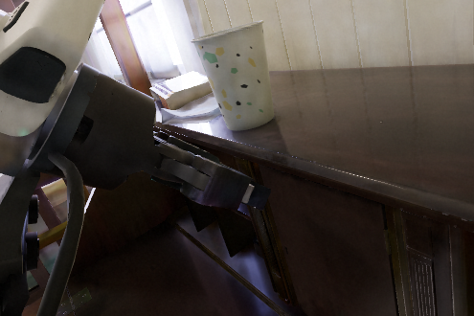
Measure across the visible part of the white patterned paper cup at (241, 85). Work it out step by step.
Real size ≈ 11.3 cm
Endpoints: (226, 28), (253, 128)
Size in the image = sqrt((253 - 226)^2 + (128 - 28)^2) = 104 px
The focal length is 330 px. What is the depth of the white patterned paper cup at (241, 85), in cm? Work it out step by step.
Distance = focal length * real size / size in the image = 330 * 11.3 / 104 = 35.9 cm
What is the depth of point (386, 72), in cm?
45.1
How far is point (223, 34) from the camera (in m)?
0.33
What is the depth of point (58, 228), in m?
1.03
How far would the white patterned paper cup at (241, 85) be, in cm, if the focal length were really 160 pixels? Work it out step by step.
Distance = focal length * real size / size in the image = 160 * 11.3 / 104 = 17.4 cm
